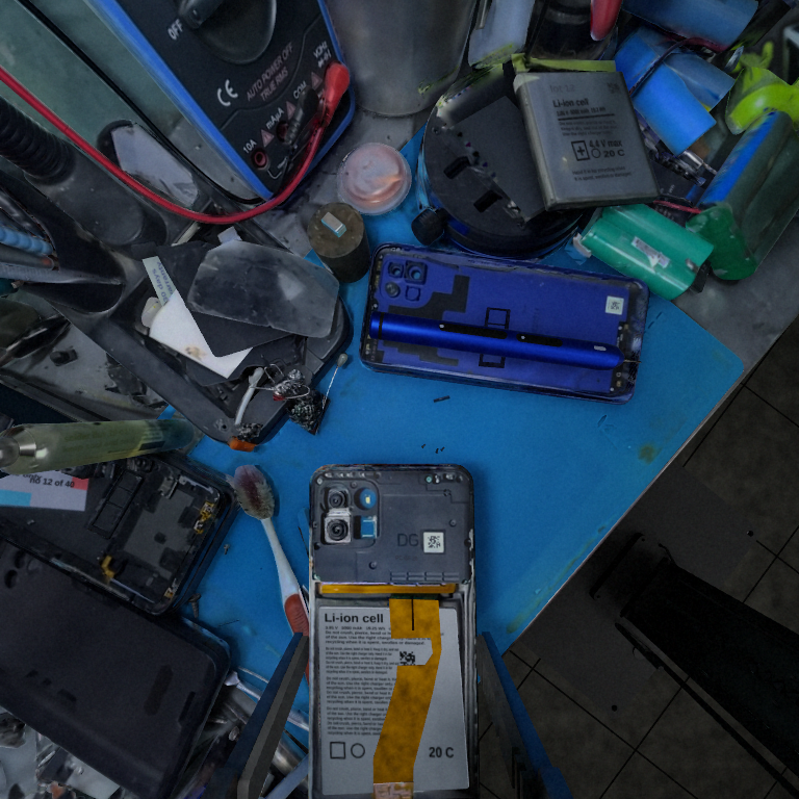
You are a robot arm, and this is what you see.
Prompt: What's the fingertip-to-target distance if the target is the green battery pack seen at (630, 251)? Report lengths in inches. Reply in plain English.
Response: The green battery pack seen at (630, 251) is 9.8 inches away.

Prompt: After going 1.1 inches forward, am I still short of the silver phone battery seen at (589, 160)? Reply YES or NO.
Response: NO

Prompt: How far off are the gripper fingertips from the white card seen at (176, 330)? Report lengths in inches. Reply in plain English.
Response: It measures 7.5 inches.

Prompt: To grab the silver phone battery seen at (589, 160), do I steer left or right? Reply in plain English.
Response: Pretty sure it's right.

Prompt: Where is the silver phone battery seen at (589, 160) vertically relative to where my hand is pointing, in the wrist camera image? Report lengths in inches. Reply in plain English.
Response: That's 9.3 inches up, gripper frame.

